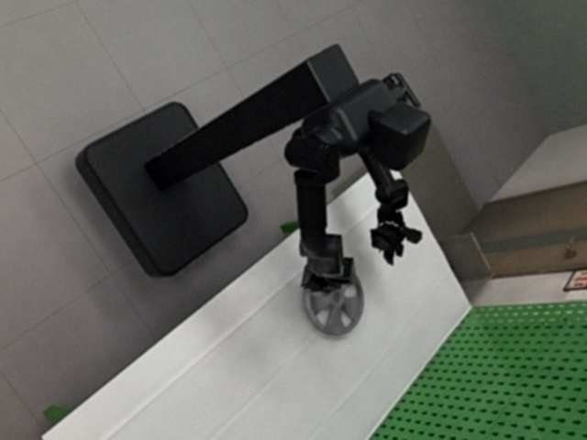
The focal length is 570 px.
What's the camera's distance to the gray spoked wheel at (x=350, y=306)? A rough figure will do. Answer: about 2.3 m
The surface at (x=19, y=70) is further than the surface at (x=366, y=83) by how much? A rough figure will do. Answer: about 0.9 m
Which is the more distant of the surface at (x=378, y=425) and the surface at (x=163, y=406)? Answer: the surface at (x=378, y=425)
Depth-wise, which is further back, the surface at (x=437, y=411) or the surface at (x=169, y=8)? Answer: the surface at (x=169, y=8)
Estimate the real-world distance between the gray spoked wheel at (x=350, y=306) and the surface at (x=163, y=406). A rough figure will do. Answer: about 0.9 m
distance the surface at (x=437, y=411) and the surface at (x=270, y=400)
A rough figure will do. Answer: about 0.7 m
What is the distance between the camera and the surface at (x=270, y=400)? A rough figure will do. Answer: about 2.1 m
Could you work out the distance between the surface at (x=378, y=425) and the surface at (x=366, y=83)? A rough figure will do. Answer: about 1.4 m
